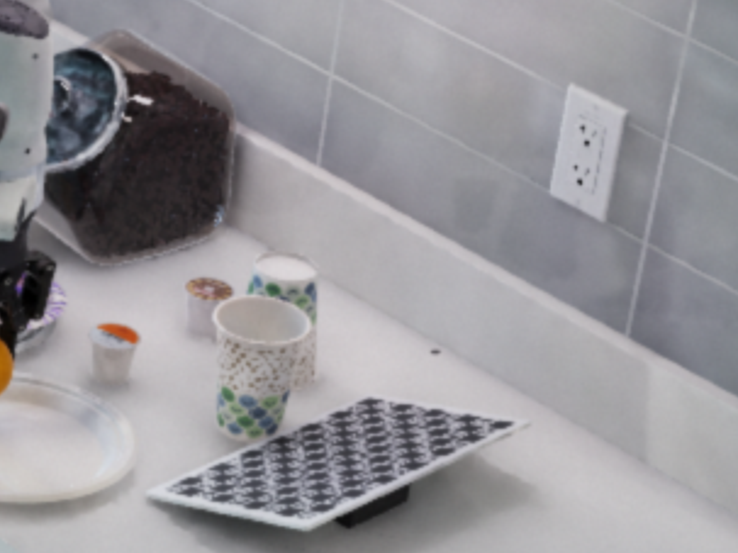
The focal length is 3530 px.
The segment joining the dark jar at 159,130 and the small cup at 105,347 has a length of 1 ft.
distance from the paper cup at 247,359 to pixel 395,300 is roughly 1 ft
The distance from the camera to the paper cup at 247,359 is 10 ft.
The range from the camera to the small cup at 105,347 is 11 ft.
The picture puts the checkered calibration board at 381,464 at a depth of 10 ft.
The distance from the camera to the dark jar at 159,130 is 11 ft.
